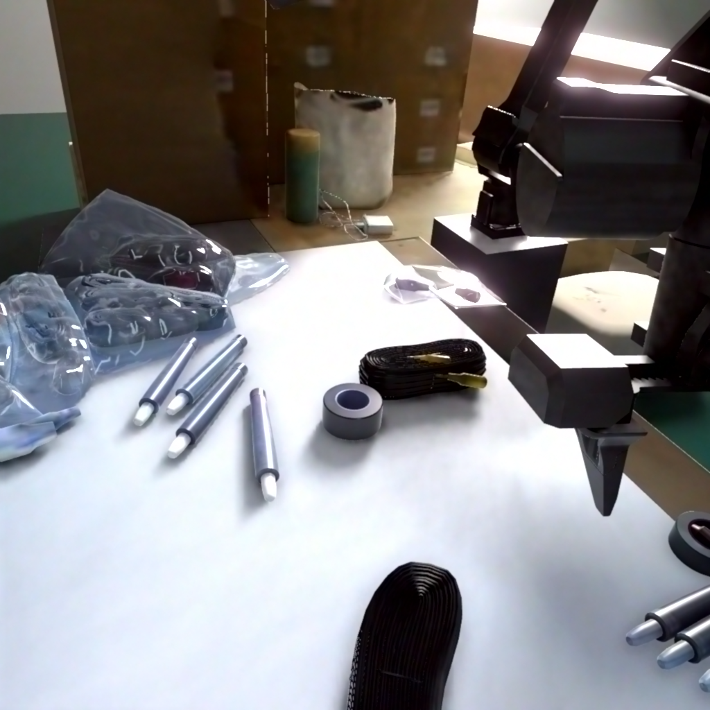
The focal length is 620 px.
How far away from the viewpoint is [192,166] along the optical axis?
1199 millimetres

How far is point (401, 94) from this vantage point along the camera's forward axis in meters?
1.52

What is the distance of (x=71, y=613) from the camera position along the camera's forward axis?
35.4 centimetres

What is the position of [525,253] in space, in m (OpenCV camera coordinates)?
(0.236, -0.141, 0.860)

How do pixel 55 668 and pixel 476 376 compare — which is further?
pixel 476 376

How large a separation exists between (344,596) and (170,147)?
1013 millimetres

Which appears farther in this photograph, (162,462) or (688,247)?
(162,462)

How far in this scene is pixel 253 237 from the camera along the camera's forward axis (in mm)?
1227

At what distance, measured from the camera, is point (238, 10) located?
1092 mm

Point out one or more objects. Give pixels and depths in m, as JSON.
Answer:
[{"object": "clear bag", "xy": [447, 281], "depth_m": 0.746}, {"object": "yellow tipped cable", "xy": [452, 354], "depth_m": 0.550}]

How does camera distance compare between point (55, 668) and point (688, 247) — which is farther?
point (55, 668)

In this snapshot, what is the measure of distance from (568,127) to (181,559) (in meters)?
0.33

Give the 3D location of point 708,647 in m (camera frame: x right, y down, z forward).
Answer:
(0.197, 0.163, 0.346)

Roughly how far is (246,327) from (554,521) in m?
0.35

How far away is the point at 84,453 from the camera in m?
0.46

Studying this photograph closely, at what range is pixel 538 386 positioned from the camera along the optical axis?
0.991ft

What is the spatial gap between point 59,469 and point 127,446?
49mm

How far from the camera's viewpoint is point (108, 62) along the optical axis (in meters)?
1.05
